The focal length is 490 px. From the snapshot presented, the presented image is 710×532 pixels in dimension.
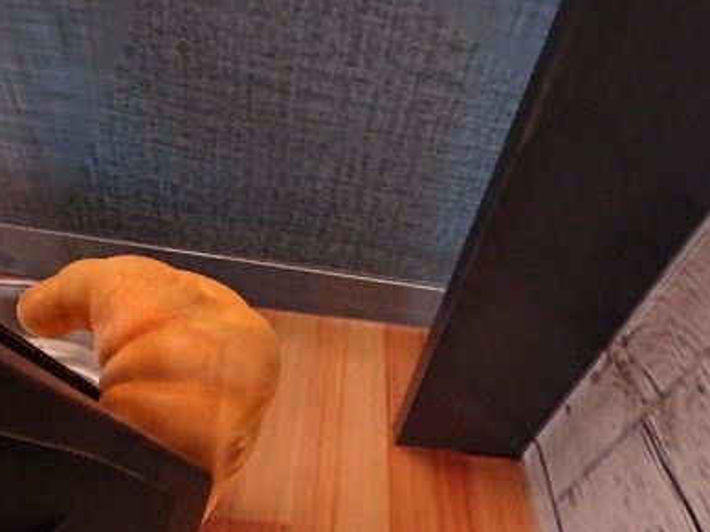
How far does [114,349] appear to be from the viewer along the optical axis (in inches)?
3.48

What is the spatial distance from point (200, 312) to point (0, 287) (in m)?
0.108

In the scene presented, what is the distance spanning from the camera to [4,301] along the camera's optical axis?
0.159 m

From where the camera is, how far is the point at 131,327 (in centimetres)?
8.8

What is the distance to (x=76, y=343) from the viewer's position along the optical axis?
17.0cm

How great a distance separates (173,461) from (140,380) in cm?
2.5

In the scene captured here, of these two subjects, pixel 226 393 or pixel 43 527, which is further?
pixel 226 393

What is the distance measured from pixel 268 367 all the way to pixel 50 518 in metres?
0.048

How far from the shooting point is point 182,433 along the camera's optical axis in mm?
78

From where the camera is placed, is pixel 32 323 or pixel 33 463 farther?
pixel 32 323

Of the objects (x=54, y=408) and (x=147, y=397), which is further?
(x=147, y=397)

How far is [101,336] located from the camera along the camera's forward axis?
0.091m

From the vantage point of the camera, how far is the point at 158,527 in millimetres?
65

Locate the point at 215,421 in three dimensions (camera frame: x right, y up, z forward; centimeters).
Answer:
(-2.5, -2.6, 8.1)

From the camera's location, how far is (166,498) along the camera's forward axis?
64mm

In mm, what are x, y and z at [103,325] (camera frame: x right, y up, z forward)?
(-50, -12, 92)
